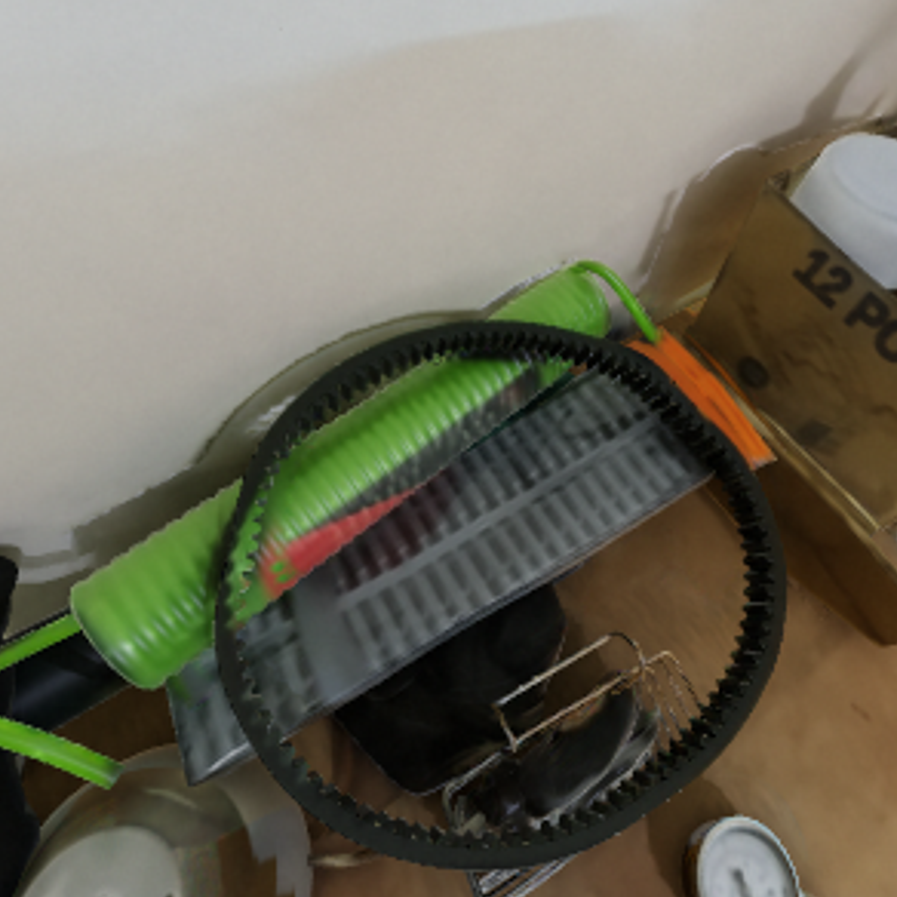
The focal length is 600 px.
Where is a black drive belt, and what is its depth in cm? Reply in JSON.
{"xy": [646, 376], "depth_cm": 35.6}
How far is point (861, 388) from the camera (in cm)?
37.9
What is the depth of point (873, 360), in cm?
36.5
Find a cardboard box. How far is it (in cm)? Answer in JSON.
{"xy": [846, 410], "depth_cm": 39.4}
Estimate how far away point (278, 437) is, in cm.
27.0
